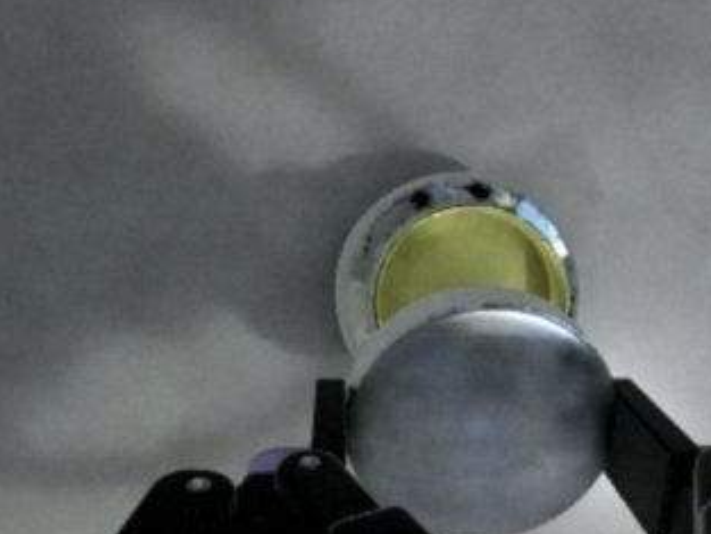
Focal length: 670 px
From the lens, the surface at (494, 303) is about 145 millimetres away.
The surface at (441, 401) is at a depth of 151 millimetres.
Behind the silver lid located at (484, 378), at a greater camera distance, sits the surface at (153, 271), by 110 millimetres.
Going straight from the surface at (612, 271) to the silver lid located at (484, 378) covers 133 millimetres.
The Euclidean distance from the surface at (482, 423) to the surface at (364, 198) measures 124 millimetres.
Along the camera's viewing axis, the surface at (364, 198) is 258 millimetres out.
